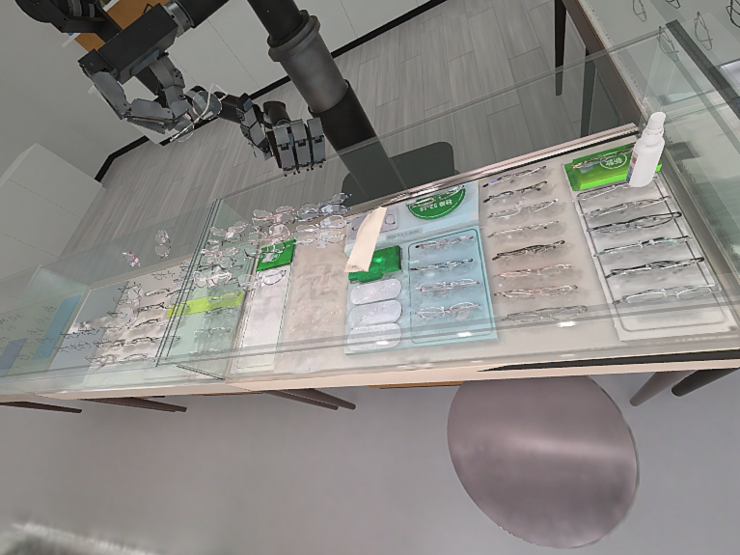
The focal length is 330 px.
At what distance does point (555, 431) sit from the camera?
0.697 meters

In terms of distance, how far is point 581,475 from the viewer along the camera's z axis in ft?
2.122

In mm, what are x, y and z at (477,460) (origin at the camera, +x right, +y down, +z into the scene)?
(239, 411, 733)

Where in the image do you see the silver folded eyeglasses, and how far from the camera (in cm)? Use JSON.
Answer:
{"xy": [338, 237], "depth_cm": 69.6}

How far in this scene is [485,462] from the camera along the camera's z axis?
724 millimetres

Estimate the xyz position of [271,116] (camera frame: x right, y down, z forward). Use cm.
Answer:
(-26.1, -42.6, 86.2)

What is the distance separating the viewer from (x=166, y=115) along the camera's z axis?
546 millimetres

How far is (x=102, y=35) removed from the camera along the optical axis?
0.863 meters

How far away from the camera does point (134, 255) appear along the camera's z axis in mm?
1108

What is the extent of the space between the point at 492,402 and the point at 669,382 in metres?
0.407

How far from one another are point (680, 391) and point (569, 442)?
626 mm

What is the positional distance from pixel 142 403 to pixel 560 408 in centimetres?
196.9

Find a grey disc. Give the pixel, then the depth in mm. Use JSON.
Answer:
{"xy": [539, 456], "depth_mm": 688}

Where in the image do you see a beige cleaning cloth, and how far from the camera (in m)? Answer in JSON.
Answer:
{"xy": [364, 242], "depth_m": 0.660}

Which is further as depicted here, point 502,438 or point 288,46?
point 288,46

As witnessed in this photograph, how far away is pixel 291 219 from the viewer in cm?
79.7

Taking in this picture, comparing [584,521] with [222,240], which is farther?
[222,240]

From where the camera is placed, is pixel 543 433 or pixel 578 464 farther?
pixel 543 433

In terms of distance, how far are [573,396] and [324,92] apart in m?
1.024

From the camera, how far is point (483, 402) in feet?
2.577
